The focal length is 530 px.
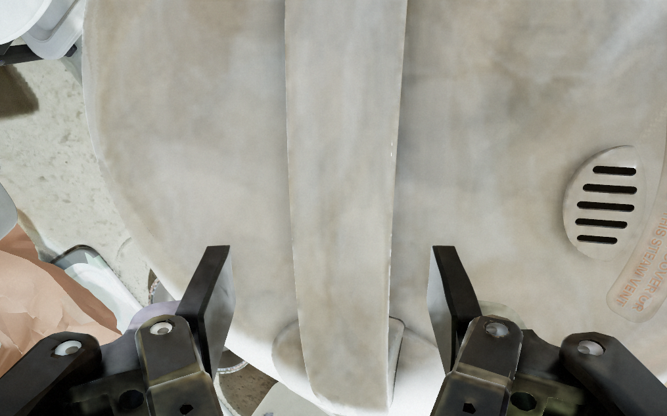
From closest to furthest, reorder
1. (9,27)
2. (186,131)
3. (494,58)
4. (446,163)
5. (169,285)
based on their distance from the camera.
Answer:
(494,58) < (446,163) < (186,131) < (169,285) < (9,27)

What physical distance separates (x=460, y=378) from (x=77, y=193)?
1.934 ft

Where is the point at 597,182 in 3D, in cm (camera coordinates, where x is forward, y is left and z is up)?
(16.1, -8.0, 0.8)

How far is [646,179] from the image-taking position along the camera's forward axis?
0.521ft

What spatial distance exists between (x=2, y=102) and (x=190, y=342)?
0.592m

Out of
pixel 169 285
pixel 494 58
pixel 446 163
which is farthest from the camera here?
pixel 169 285

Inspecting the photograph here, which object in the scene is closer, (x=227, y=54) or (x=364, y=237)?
(x=364, y=237)

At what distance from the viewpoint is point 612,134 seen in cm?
15.6

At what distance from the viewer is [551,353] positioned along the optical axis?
0.119m

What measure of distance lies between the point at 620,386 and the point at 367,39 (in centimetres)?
9.6

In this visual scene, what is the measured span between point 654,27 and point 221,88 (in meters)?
0.138

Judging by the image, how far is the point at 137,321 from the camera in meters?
0.129

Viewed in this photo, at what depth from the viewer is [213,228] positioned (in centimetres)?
22.6

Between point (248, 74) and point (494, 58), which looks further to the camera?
point (248, 74)

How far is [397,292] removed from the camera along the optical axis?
0.700ft

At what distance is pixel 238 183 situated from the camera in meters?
0.215

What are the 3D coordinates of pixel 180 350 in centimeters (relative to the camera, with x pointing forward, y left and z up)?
(11.0, 3.2, -2.9)

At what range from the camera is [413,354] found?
0.694 ft

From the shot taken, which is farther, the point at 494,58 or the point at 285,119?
the point at 285,119

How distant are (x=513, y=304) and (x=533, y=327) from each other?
0.034 ft

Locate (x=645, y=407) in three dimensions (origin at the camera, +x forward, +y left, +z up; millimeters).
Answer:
(97, -57, -36)

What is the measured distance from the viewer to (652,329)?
17.4 cm

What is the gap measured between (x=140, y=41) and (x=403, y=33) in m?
0.107
